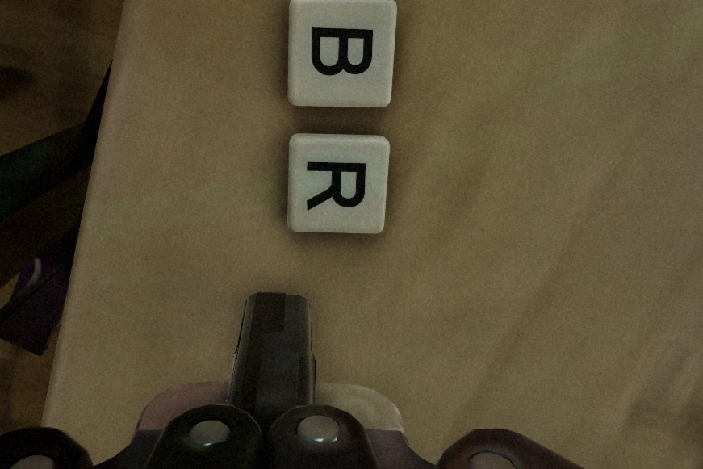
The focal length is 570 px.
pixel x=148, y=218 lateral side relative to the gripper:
left
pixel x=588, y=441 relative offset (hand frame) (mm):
right: 71, then down: 33, then forward: 10
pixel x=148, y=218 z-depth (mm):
116
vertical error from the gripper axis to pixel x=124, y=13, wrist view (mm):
up: 60
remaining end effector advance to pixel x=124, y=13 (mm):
11
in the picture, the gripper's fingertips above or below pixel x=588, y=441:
above
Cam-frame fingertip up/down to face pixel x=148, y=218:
up
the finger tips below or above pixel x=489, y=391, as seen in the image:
above
